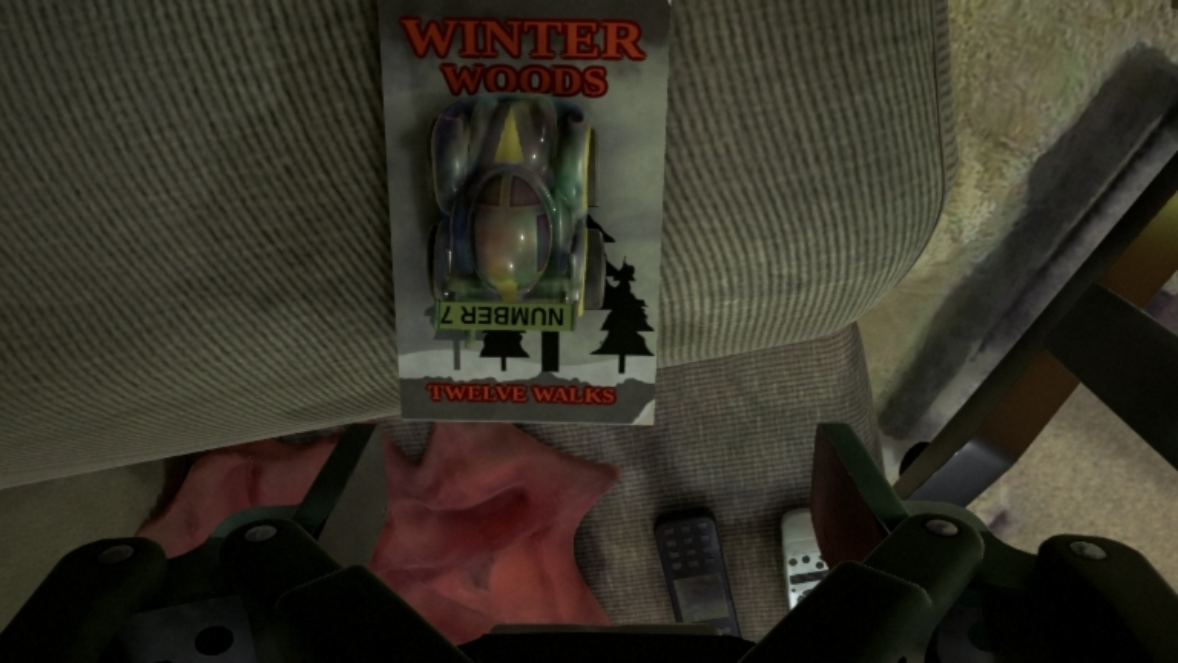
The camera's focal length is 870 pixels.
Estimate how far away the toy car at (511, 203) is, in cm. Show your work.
True span ≈ 8.3 cm
Endpoints: (505, 92), (519, 329)
Span in pixels = √((519 - 505)² + (329 - 92)²) = 237 px
Depth = focal length · true span / span in pixels = 870 · 8.3 / 237 = 30.5 cm
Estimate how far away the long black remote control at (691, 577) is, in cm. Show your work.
True span ≈ 5.3 cm
Endpoints: (665, 583), (727, 570)
Span in pixels = √((727 - 665)² + (583 - 570)²) = 63 px
Depth = focal length · true span / span in pixels = 870 · 5.3 / 63 = 73.2 cm
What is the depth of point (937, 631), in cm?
12.7
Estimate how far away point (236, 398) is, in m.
0.421
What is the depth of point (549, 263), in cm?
30.2
